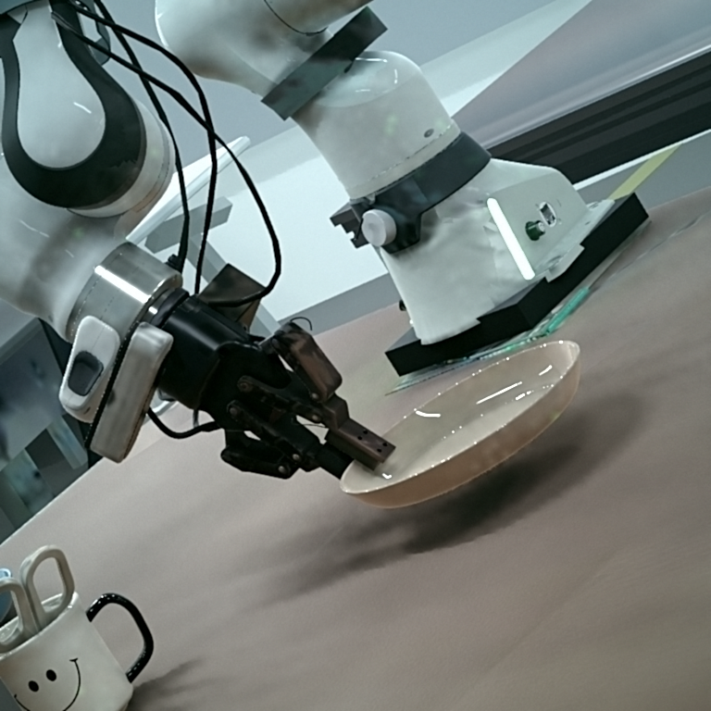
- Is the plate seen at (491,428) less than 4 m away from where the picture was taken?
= Yes.
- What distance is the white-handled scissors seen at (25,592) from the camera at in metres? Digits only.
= 1.84
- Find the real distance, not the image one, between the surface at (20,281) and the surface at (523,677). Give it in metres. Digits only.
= 0.60
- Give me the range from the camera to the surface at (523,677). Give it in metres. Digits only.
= 1.51
